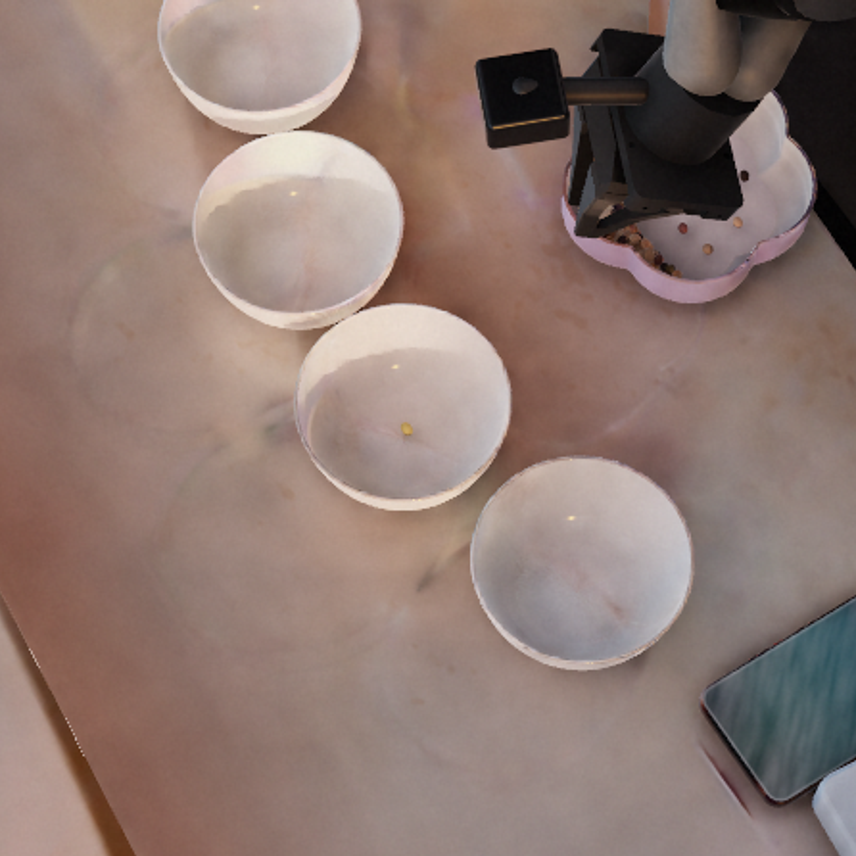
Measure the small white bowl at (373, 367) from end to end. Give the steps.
Physical size ≈ 12.1 cm
Edges: (328, 479), (477, 330)
Apparent size = √((477 − 328)² + (479 − 330)²) = 211 px
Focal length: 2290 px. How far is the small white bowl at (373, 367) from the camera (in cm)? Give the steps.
Depth = focal length × physical size ÷ apparent size = 2290 × 12.1 ÷ 211 = 131.3 cm
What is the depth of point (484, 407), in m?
1.283
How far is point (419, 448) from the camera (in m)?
1.291
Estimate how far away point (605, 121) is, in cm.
117.8
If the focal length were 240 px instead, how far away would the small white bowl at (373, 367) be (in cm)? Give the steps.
Depth = focal length × physical size ÷ apparent size = 240 × 12.1 ÷ 211 = 13.8 cm
